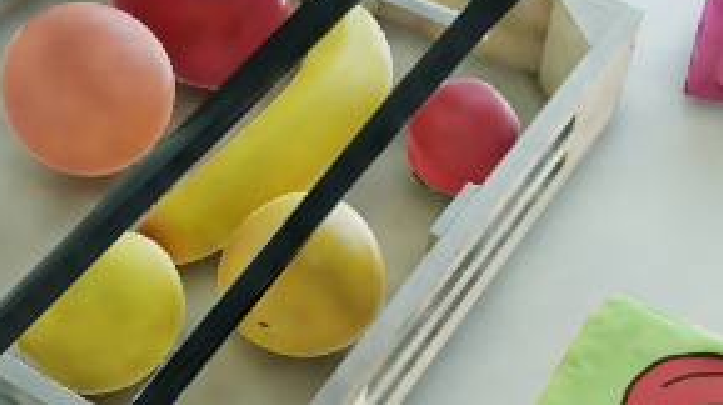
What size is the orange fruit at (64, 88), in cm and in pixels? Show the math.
True size: about 7.0 cm
Edge pixels: (0, 88), (175, 88)
Apparent size = 175 - 0 = 175 px
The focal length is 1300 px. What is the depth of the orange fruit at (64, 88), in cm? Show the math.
Depth = focal length * true size / apparent size = 1300 * 7.0 / 175 = 52.0 cm
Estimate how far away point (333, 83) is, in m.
0.54
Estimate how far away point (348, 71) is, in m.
0.55
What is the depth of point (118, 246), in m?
0.46
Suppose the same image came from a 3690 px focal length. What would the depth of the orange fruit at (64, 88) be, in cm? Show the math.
Depth = focal length * true size / apparent size = 3690 * 7.0 / 175 = 147.6 cm
